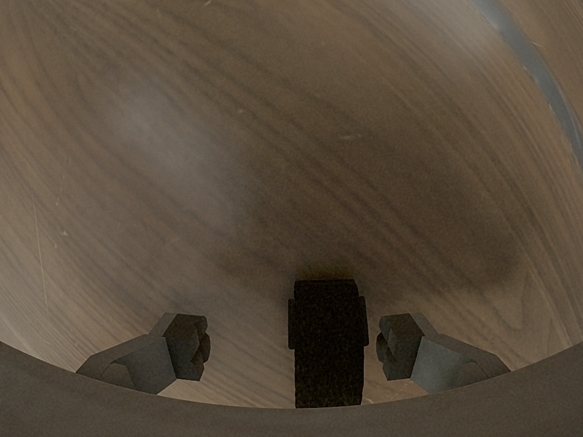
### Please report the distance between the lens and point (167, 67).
9.7cm

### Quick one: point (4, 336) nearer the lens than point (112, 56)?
no

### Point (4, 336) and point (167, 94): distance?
24.4cm

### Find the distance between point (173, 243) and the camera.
11.3cm

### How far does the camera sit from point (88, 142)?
10.3cm

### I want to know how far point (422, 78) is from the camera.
9.7cm

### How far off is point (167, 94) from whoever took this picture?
10.0cm

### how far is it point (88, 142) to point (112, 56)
4.1cm

